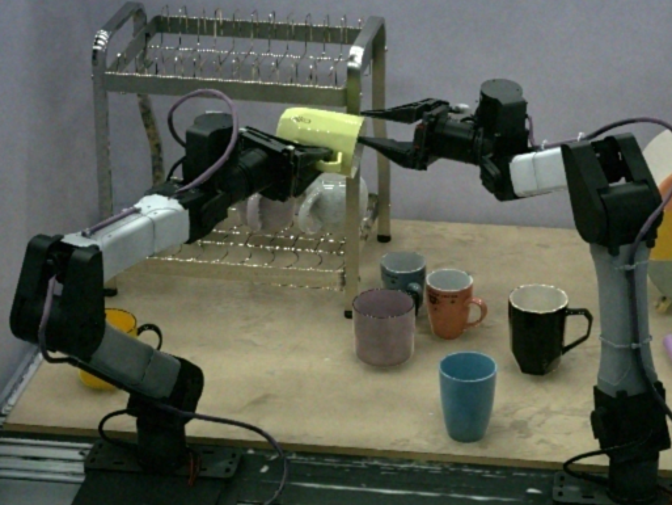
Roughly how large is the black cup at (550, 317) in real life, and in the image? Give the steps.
True span ≈ 12.3 cm
Opposite edges: (550, 286), (550, 372)
Apparent span = 372 − 286 = 86 px
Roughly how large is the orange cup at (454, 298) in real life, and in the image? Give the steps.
True span ≈ 10.0 cm
Opposite edges: (447, 268), (463, 334)
Apparent span = √((463 − 447)² + (334 − 268)²) = 68 px
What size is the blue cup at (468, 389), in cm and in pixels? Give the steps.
True span ≈ 12.3 cm
Opposite edges: (468, 351), (468, 443)
Apparent span = 443 − 351 = 92 px
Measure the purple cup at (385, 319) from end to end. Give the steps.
True span ≈ 12.0 cm
Opposite edges: (385, 288), (385, 367)
Apparent span = 367 − 288 = 79 px
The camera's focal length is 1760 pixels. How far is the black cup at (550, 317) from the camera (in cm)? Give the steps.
Depth = focal length × true span / apparent span = 1760 × 12.3 / 86 = 251.7 cm
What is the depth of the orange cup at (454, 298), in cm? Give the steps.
Depth = focal length × true span / apparent span = 1760 × 10.0 / 68 = 258.8 cm
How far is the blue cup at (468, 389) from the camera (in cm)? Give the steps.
Depth = focal length × true span / apparent span = 1760 × 12.3 / 92 = 235.3 cm
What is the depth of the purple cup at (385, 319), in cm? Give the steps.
Depth = focal length × true span / apparent span = 1760 × 12.0 / 79 = 267.3 cm
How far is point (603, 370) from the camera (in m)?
2.185
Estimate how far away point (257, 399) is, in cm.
246.7
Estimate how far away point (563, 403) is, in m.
2.460
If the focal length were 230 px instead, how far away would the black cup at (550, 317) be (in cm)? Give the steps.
Depth = focal length × true span / apparent span = 230 × 12.3 / 86 = 32.9 cm
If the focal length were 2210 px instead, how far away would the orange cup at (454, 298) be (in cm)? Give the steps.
Depth = focal length × true span / apparent span = 2210 × 10.0 / 68 = 325.0 cm
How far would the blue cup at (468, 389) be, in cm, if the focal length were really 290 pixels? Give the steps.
Depth = focal length × true span / apparent span = 290 × 12.3 / 92 = 38.8 cm
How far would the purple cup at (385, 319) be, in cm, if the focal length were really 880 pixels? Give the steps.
Depth = focal length × true span / apparent span = 880 × 12.0 / 79 = 133.7 cm
